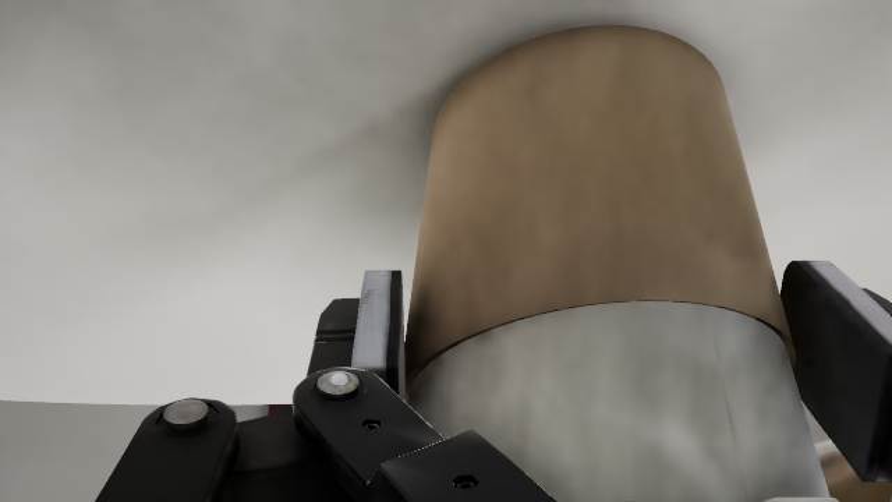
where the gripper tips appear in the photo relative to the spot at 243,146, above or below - below
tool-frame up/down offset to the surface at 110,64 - up 1.6 in
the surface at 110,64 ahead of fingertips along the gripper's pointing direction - 0.6 in
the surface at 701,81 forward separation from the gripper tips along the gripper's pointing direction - 0.3 in
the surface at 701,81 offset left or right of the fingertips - right 0.8 in
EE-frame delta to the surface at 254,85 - left 2.5 in, up 1.4 in, forward 0.8 in
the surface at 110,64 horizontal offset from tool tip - left 3.5 in
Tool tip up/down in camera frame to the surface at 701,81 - up
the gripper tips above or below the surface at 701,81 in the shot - below
